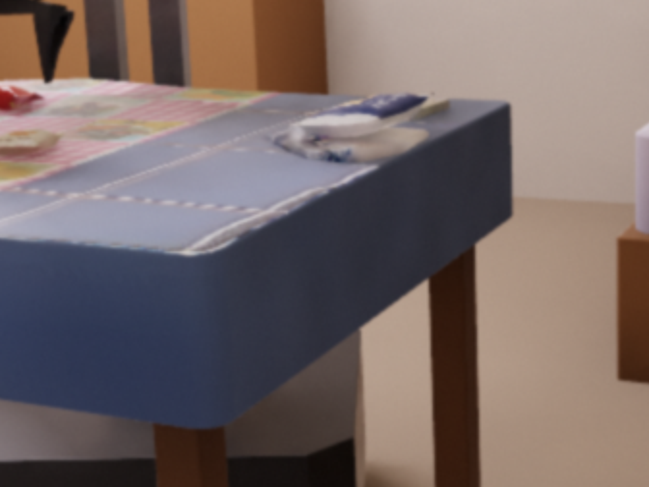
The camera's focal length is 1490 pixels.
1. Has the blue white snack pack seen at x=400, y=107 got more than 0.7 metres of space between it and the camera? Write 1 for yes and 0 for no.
1
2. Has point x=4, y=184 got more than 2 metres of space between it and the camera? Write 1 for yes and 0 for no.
0
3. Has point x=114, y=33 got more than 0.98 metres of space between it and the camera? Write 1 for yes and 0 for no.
1
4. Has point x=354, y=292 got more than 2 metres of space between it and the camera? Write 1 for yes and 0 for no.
0
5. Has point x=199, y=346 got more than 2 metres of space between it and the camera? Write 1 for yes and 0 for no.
0
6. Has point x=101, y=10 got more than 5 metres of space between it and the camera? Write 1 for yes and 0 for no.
0
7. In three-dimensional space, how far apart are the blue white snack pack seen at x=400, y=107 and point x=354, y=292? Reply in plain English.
The real-world distance between the blue white snack pack seen at x=400, y=107 and point x=354, y=292 is approximately 0.22 metres.
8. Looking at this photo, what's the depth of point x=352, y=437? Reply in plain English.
The scene depth at point x=352, y=437 is 2.06 metres.
